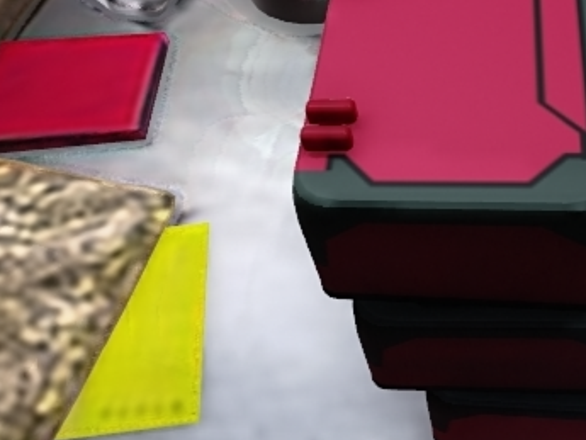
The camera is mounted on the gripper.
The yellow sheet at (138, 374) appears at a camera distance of 29 centimetres.
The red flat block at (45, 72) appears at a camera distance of 40 centimetres.
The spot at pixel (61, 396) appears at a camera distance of 29 centimetres.
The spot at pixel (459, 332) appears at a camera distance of 18 centimetres.
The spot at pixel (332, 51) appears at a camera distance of 18 centimetres.
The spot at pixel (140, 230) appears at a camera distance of 33 centimetres.
